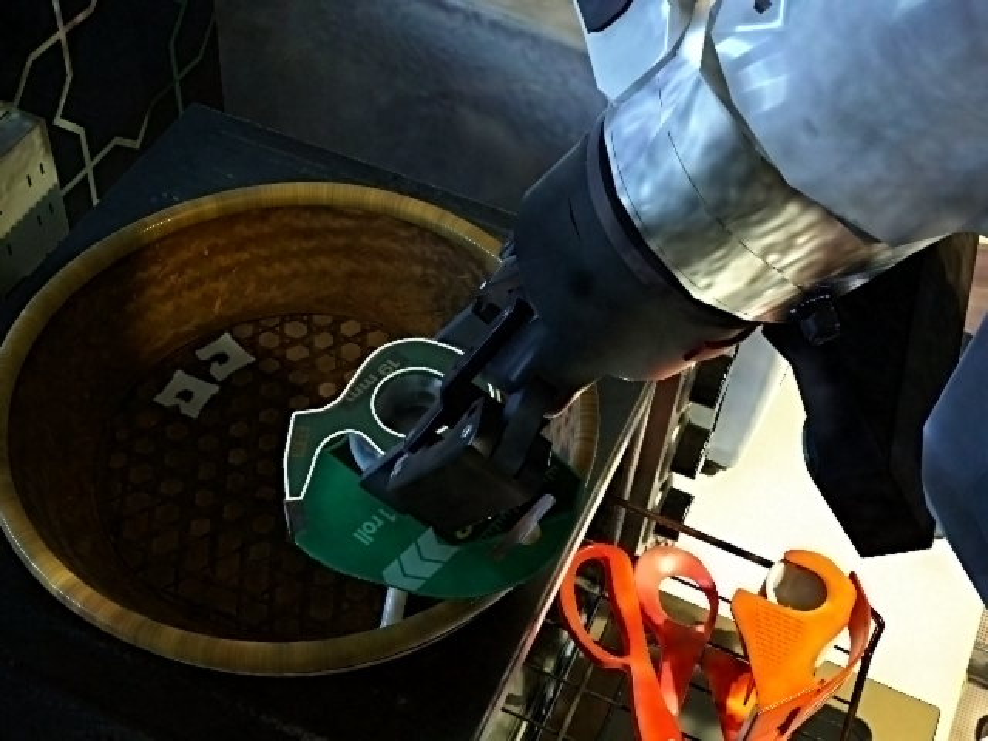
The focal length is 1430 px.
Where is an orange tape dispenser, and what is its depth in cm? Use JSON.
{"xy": [775, 676], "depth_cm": 64.7}
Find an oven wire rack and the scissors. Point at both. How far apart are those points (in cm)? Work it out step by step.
Oven wire rack: pixel (664, 519), depth ≈ 74.5 cm
Scissors: pixel (680, 650), depth ≈ 70.5 cm
Offset across the image ≈ 6.1 cm
Depth offset = 74.5 - 70.5 = 4.0 cm
Total distance = √(offset across the image² + depth offset²) = √(6.1² + 4.0²) = 7.3 cm
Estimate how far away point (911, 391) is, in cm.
40.7
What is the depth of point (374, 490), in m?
0.51
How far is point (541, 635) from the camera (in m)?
0.79
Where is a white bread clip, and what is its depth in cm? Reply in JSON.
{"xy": [226, 341], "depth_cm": 66.6}
